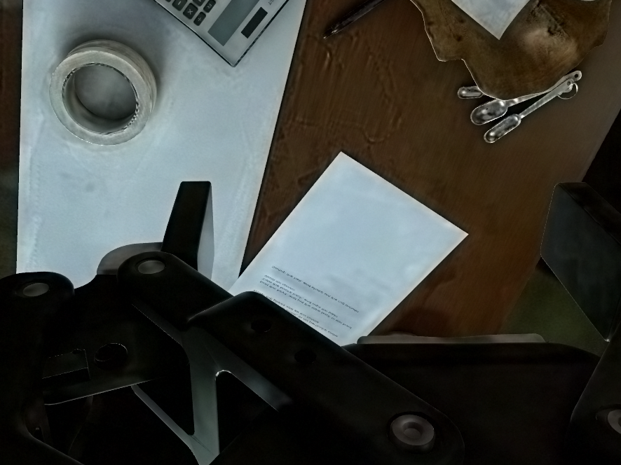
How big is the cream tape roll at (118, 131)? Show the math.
Physical size ≈ 10.8 cm
Opposite edges: (55, 68), (149, 115)
Apparent size = √((149 - 55)² + (115 - 68)²) = 105 px
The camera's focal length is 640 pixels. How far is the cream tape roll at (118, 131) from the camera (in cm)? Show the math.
Distance from the camera = focal length × physical size / apparent size = 640 × 10.8 / 105 = 65.8 cm
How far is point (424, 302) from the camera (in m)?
0.920
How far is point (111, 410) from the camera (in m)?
1.280
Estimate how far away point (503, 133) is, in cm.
77.6
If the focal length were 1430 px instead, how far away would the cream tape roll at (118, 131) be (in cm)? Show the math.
Distance from the camera = focal length × physical size / apparent size = 1430 × 10.8 / 105 = 147.1 cm
